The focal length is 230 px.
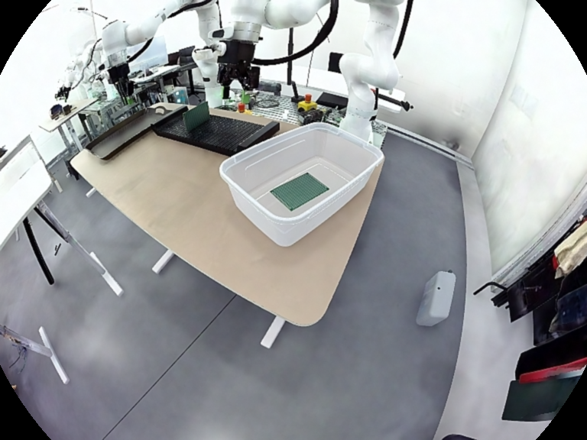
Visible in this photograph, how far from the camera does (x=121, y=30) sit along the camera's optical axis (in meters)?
0.419

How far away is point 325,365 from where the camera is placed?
39.64 inches

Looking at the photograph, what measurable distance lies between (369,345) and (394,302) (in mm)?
329

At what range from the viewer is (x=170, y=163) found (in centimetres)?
60.0

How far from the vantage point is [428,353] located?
1.015m

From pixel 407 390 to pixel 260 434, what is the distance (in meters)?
0.813

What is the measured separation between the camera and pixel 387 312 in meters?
1.205

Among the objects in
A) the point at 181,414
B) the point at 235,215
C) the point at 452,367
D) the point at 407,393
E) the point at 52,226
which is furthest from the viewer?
the point at 52,226

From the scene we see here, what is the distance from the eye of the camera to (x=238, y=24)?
383 mm

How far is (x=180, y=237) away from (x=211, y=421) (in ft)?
3.434

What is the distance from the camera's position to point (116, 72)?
1.677 feet

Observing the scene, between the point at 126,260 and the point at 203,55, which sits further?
the point at 126,260

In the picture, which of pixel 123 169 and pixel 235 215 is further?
pixel 123 169

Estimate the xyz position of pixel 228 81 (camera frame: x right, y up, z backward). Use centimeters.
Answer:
(-18.1, 38.4, -52.5)

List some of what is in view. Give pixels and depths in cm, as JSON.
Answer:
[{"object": "black pcb rack", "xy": [231, 139], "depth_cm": 63.9}, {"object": "clear plastic box", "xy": [332, 154], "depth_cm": 59.5}, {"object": "dark tray", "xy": [126, 131], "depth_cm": 77.2}, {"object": "green pcb", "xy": [290, 194], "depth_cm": 51.7}]

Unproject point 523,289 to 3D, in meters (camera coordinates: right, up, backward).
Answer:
(1.461, -0.438, -0.843)

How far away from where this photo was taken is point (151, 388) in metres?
0.818

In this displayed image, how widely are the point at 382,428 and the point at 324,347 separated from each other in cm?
59.1
